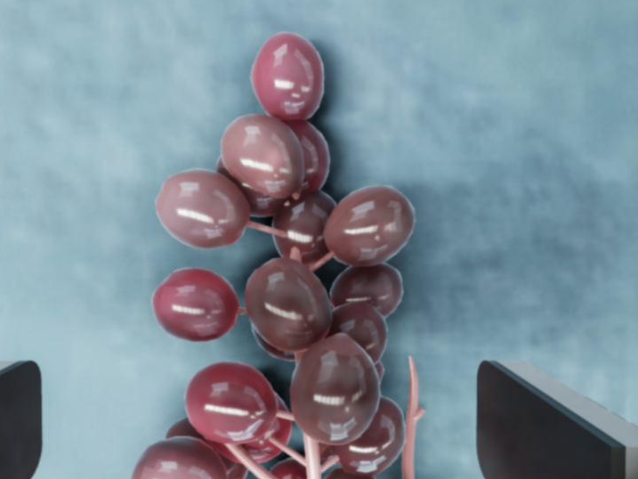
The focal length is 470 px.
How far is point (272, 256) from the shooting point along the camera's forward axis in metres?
0.137

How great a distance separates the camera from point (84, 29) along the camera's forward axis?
132mm

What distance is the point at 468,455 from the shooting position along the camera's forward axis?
0.463ft

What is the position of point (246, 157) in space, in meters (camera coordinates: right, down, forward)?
(-0.018, -0.020, 0.111)

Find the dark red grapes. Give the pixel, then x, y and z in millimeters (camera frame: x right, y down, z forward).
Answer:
(283,304), at (-8, 14, 99)

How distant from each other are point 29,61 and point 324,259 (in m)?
0.104

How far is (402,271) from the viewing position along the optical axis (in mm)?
139

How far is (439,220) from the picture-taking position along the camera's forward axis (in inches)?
5.47

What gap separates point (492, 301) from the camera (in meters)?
0.140

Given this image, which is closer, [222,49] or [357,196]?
[357,196]

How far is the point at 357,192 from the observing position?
0.116 meters

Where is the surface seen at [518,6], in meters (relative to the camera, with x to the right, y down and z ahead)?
(0.057, -0.067, 0.139)

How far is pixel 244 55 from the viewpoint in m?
0.135

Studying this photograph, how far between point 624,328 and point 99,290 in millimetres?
154

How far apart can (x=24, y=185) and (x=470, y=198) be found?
5.13 inches

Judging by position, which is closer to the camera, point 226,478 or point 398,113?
point 226,478

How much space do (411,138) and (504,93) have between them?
3.0 centimetres

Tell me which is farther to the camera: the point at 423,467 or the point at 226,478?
the point at 423,467
